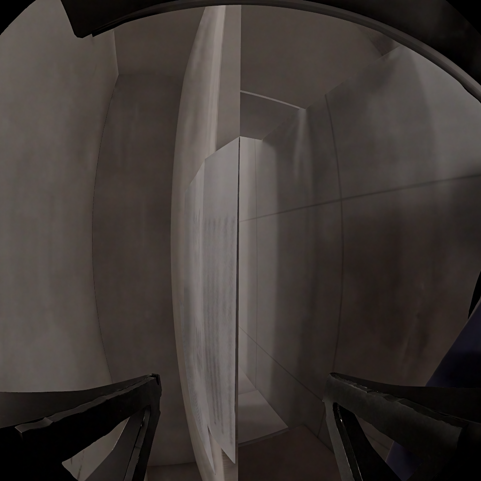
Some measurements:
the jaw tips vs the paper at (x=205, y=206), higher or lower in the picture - lower
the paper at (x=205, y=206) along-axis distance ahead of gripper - 5.0 centimetres
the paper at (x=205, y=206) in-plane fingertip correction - left: 2.0 centimetres and up: 7.8 centimetres
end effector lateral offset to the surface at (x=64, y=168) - left: 30.8 centimetres
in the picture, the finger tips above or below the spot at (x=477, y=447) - above
